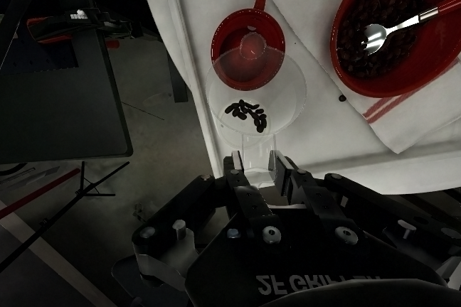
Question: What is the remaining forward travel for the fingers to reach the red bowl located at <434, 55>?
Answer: 13.8 centimetres

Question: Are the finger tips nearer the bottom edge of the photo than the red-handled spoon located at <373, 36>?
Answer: yes

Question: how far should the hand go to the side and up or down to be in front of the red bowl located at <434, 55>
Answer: 25.6 centimetres right and 9.3 centimetres up

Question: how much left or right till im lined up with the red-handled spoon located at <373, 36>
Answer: 18.9 centimetres right

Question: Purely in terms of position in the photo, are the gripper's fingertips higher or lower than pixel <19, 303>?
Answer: higher

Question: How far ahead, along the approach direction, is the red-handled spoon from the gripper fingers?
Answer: 16.6 centimetres

